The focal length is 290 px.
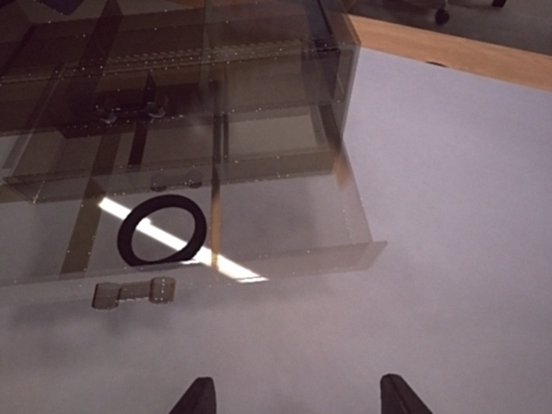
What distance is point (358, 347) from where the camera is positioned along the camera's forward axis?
0.166 meters

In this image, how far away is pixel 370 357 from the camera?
163mm

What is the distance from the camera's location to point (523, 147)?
0.235 meters

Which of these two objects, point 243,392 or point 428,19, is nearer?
point 243,392

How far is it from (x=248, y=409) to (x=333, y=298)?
7.5 cm

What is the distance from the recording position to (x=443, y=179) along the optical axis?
22.3cm

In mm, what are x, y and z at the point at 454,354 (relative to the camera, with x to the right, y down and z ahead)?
(98, 81, 162)

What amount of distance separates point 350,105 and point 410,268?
6.14 inches

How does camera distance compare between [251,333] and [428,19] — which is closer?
[251,333]

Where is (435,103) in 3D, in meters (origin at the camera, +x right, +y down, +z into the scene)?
(0.143, -0.093, 0.266)

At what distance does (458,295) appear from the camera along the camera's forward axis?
17.8 centimetres

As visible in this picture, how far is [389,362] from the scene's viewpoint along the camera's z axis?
0.162 m

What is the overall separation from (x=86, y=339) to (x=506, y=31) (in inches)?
76.40

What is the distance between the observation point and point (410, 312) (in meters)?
0.175

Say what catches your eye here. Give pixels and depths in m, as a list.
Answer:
- black ring [197, 214]: 0.161 m

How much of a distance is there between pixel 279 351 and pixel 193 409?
3.93 inches

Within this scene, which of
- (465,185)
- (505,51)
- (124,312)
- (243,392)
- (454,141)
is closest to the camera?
(243,392)

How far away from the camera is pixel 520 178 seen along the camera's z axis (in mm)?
220
